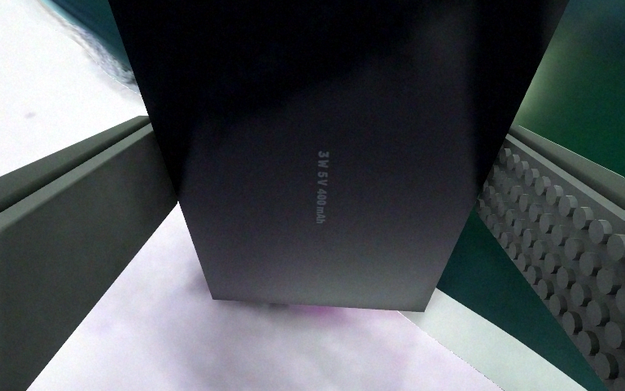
Depth of the surface at x=247, y=219 from the viewer?
=> 105 mm
Depth of the surface at x=517, y=308 from the viewer?
=> 141 mm
Depth of the surface at x=169, y=95 from the viewer?
=> 78 mm
Depth of the surface at x=368, y=281 from the viewer?
=> 124 mm
Depth of the surface at x=430, y=6 from the viewer?
=> 63 mm
Depth of the surface at x=277, y=75 from the viewer?
=> 73 mm
Could you estimate how far the surface at x=452, y=119 is from the camera?
=> 78 mm
